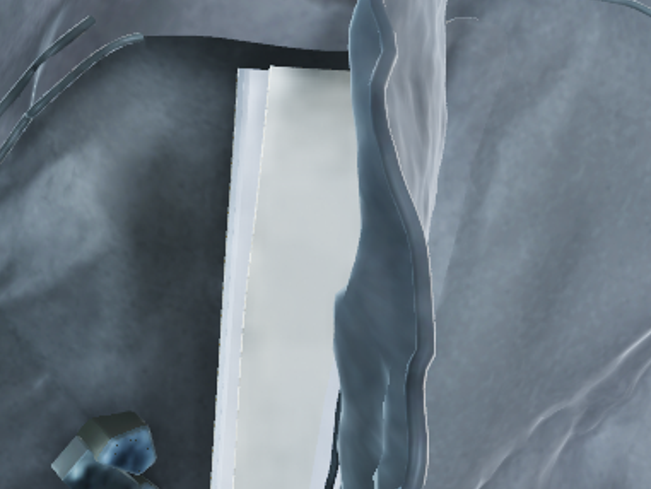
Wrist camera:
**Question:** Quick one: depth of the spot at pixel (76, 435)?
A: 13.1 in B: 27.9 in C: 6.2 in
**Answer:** A

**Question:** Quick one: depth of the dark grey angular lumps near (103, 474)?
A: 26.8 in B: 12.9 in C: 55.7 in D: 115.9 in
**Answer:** B

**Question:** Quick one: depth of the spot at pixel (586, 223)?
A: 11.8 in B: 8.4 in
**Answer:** A

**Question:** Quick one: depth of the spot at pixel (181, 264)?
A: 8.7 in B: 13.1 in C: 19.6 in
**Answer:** B

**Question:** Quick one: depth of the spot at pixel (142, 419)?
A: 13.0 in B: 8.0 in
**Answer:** A

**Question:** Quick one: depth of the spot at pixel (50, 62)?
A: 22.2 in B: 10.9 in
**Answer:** B

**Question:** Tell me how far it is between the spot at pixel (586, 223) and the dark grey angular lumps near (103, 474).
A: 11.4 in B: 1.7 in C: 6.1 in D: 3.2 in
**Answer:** C

